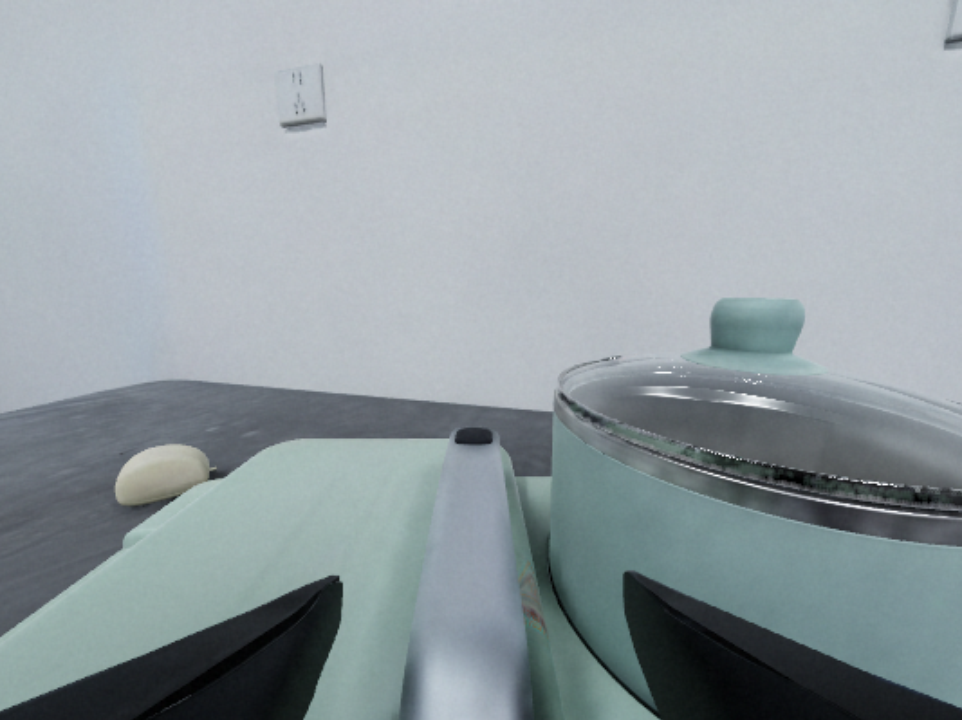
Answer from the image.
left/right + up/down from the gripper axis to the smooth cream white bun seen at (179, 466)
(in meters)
Left by 0.272 m, then down by 0.024 m
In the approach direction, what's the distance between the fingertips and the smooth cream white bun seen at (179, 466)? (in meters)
0.247 m
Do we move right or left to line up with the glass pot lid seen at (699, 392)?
Right
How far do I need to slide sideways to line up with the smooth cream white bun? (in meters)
Left by 0.272 m
